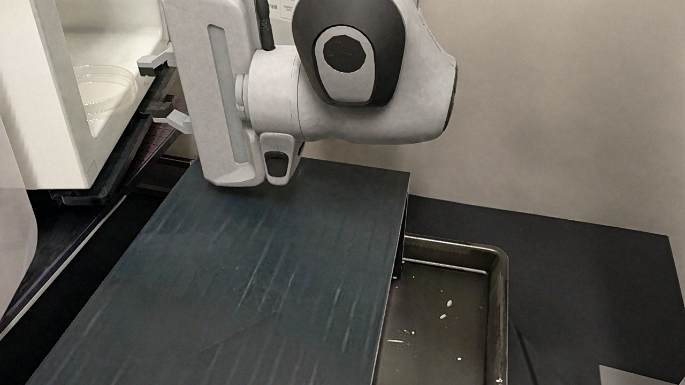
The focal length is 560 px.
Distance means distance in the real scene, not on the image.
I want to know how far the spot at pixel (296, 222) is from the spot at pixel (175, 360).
188 millimetres.
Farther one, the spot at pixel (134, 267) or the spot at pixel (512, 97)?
The spot at pixel (512, 97).
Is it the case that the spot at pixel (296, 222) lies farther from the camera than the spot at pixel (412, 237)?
No.
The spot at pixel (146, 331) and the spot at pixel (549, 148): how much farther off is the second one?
317 millimetres.
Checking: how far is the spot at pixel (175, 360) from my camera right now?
433 millimetres.
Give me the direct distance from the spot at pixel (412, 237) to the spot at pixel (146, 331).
376 millimetres.
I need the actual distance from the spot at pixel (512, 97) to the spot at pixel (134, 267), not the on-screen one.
511 millimetres.
